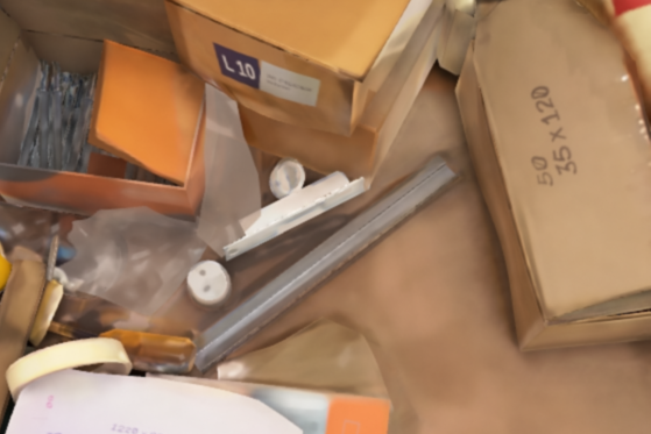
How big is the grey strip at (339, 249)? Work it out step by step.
Actual span ≈ 26.3 cm
Edges: (194, 361), (447, 166)
Apparent span = √((447 - 194)² + (361 - 166)²) = 319 px
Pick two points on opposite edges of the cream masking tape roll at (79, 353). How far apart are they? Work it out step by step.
Actual span ≈ 8.2 cm
Edges: (7, 381), (125, 351)
Apparent span = √((125 - 7)² + (381 - 351)²) = 122 px
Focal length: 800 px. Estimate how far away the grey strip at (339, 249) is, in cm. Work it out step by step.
Distance from the camera = focal length × actual span / apparent span = 800 × 26.3 / 319 = 66.0 cm
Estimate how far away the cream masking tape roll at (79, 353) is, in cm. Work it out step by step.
Distance from the camera = focal length × actual span / apparent span = 800 × 8.2 / 122 = 53.8 cm
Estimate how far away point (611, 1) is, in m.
0.56
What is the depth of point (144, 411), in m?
0.57
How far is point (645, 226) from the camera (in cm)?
52.6
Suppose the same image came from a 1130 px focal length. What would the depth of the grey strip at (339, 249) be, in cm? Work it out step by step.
Distance from the camera = focal length × actual span / apparent span = 1130 × 26.3 / 319 = 93.2 cm
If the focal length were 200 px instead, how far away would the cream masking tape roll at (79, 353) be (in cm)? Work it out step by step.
Distance from the camera = focal length × actual span / apparent span = 200 × 8.2 / 122 = 13.4 cm
